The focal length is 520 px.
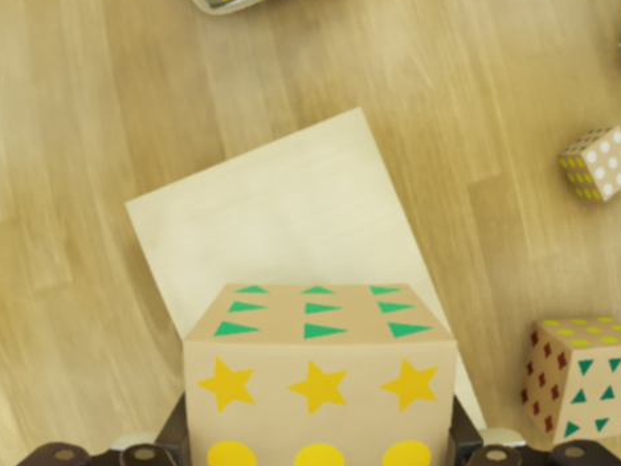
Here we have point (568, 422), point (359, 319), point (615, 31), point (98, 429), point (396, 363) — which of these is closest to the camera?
point (396, 363)

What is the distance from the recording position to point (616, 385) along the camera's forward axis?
0.227 metres

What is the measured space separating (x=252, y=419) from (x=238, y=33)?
205 millimetres

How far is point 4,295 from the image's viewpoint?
0.931 ft

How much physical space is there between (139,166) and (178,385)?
128 millimetres

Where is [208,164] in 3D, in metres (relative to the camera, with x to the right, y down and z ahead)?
(-0.054, -0.036, 0.270)

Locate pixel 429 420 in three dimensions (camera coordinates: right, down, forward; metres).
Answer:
(0.031, 0.050, 0.128)

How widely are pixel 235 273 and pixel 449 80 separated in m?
0.152

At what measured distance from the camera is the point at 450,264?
0.274 metres

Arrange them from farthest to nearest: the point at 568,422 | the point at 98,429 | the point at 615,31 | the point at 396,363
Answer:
1. the point at 98,429
2. the point at 615,31
3. the point at 568,422
4. the point at 396,363

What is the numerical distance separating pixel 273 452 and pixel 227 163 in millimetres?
121

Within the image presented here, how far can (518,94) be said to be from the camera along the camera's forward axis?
10.28 inches

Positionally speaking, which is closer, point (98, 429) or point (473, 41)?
point (473, 41)

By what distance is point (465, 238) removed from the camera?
27.2 centimetres

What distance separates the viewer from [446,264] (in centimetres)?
27.4

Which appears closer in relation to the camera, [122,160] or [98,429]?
[122,160]

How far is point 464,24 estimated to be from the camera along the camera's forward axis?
0.257 meters

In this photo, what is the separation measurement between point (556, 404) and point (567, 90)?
6.74 inches

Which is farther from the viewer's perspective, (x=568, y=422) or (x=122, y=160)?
(x=122, y=160)

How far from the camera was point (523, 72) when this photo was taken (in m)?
0.259

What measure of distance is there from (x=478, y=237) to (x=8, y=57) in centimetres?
29.6

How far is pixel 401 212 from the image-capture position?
21.1 cm

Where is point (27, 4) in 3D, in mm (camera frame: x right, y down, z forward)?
(-176, -132, 260)
